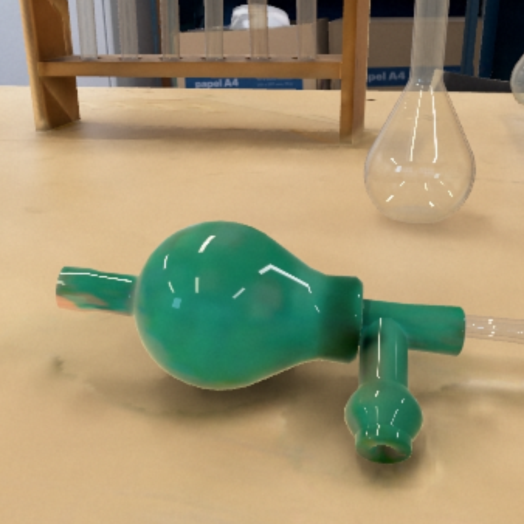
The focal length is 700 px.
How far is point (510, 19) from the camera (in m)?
2.116
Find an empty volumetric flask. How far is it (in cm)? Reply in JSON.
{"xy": [434, 172], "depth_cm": 33.7}
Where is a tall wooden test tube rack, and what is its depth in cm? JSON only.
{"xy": [51, 53], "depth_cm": 62.5}
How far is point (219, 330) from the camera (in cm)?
19.2
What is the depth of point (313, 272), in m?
0.209
